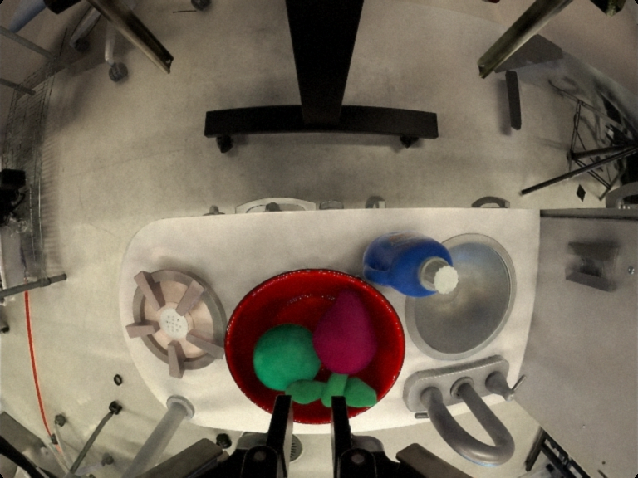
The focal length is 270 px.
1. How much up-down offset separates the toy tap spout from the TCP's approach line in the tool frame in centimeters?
Down by 8.5 cm
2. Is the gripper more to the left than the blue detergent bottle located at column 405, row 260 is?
Yes
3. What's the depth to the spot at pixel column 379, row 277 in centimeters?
20.8 cm
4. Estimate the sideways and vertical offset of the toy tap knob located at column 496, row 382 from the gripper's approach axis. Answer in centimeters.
Right by 23.2 cm, down by 11.3 cm
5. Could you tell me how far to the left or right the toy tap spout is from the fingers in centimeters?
Right by 11.3 cm
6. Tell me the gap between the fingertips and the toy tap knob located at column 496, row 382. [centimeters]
29.5 cm
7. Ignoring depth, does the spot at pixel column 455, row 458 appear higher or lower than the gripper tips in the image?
Lower
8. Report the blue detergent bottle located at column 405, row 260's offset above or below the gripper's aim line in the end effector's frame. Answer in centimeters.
Up by 6.2 cm
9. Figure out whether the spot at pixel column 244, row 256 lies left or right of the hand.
Left
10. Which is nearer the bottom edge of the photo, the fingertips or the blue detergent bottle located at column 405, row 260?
The fingertips
